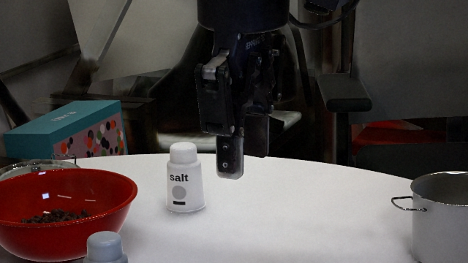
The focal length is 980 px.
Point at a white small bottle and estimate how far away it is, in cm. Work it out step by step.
Position in the image: (188, 196)
Edges: (183, 164), (186, 213)
Size in the image = sqrt((186 - 183)**2 + (213 - 164)**2) = 49 px
Physical size ~ 5.5 cm
Depth = focal length * physical size / size in the image = 980 * 5.5 / 49 = 110.0 cm
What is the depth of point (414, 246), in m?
0.94
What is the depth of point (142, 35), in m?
2.45
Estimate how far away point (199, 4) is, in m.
0.78
